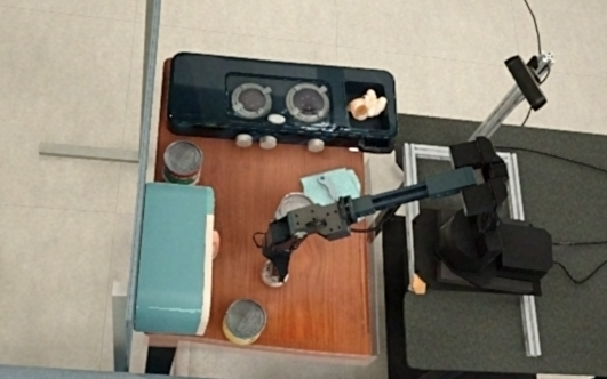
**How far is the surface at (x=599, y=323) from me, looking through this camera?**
approximately 153 centimeters

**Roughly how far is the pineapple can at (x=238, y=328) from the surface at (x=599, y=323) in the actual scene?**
approximately 71 centimeters

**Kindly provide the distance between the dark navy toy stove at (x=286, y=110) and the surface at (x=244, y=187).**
approximately 17 centimeters

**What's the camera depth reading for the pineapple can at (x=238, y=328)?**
approximately 129 centimeters

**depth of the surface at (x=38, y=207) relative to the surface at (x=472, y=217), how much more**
approximately 67 centimeters

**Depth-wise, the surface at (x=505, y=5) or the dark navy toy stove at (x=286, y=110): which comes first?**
the dark navy toy stove at (x=286, y=110)

